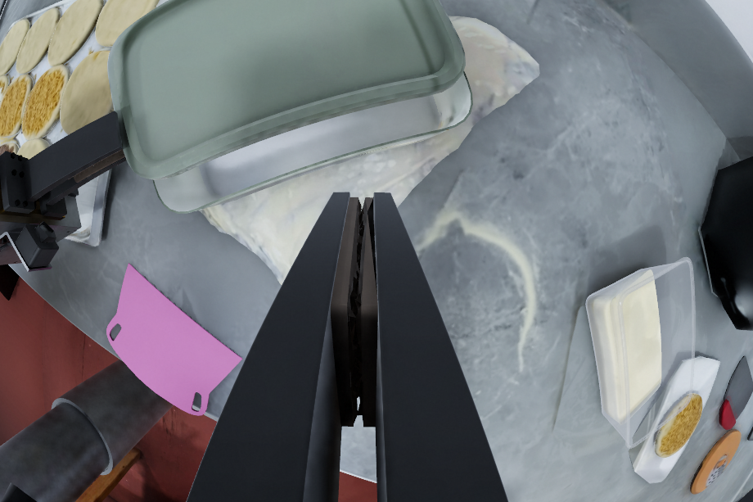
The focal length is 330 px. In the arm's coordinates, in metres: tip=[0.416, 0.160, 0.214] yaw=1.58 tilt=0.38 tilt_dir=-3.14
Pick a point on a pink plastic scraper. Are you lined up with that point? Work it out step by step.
Pink plastic scraper: pixel (178, 353)
Where the gripper would land: (365, 232)
Error right in the image ≈ -0.178 m
Error up in the image ≈ -0.109 m
Image right, in the arm's axes = (cos(yaw), sin(yaw)) = (cos(1.58), sin(1.58)) = (-0.009, 1.000)
Image up, in the arm's axes = (-sin(yaw), cos(yaw)) = (-1.000, -0.009)
Move = error right · image right + error up · image up = -0.178 · (-0.009, 1.000) + (-0.109) · (-1.000, -0.009) = (0.111, -0.177) m
Target = tip + move = (0.416, 0.160) + (0.111, -0.177) = (0.527, -0.017) m
Distance to move = √(0.111² + (-0.177)²) = 0.209 m
Lined up (within 0.02 m)? 0.209 ≥ 0.02, so no
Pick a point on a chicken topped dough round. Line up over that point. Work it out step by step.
Chicken topped dough round: pixel (47, 113)
Where the gripper would land: (365, 232)
Error right in the image ≈ -0.376 m
Error up in the image ≈ 0.158 m
Image right, in the arm's axes = (cos(yaw), sin(yaw)) = (cos(1.58), sin(1.58)) = (-0.009, 1.000)
Image up, in the arm's axes = (-sin(yaw), cos(yaw)) = (-1.000, -0.009)
Move = error right · image right + error up · image up = -0.376 · (-0.009, 1.000) + 0.158 · (-1.000, -0.009) = (-0.155, -0.377) m
Target = tip + move = (0.416, 0.160) + (-0.155, -0.377) = (0.261, -0.217) m
Distance to move = √((-0.155)² + (-0.377)²) = 0.408 m
Lined up before moving (within 0.02 m)? 0.408 ≥ 0.02, so no
